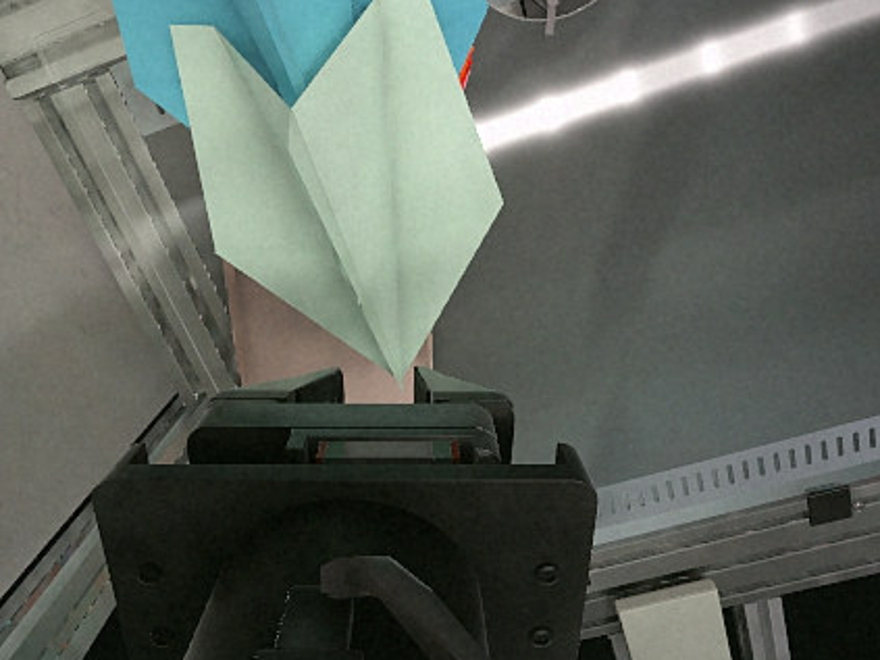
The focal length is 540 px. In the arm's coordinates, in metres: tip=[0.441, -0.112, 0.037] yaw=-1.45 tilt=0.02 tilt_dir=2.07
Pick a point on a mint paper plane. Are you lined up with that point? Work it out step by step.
Mint paper plane: at (375, 161)
Spot straight below the gripper: (390, 313)
Gap right in the picture ≈ -0.003 m
Gap up in the picture ≈ 0.081 m
Picture right, in the arm's axes = (cos(yaw), sin(yaw)) = (cos(-1.45), sin(-1.45)) = (0.121, -0.993)
Picture up, in the arm's axes = (-sin(yaw), cos(yaw)) = (0.993, 0.121)
Move = gap right · picture right + gap up · picture up = -0.003 · (0.121, -0.993) + 0.081 · (0.993, 0.121) = (0.080, 0.013) m
New position = tip + move = (0.441, -0.112) + (0.080, 0.013) = (0.521, -0.099) m
Length of the move = √(0.080² + 0.013²) = 0.081 m
Lined up (within 0.02 m)? 0.081 ≥ 0.02, so no
